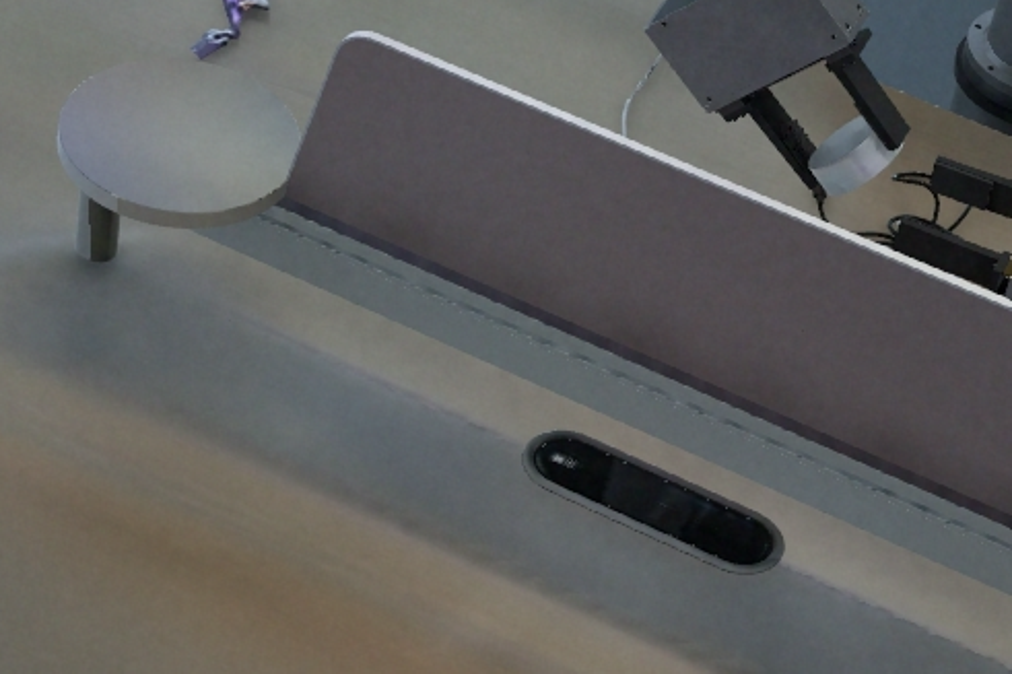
(1) How long is the black desk power outlet in reality? [metres] Number only.
Solution: 0.21
(2) distance from camera to the round grey disc? [metres] Number only.
Solution: 2.94
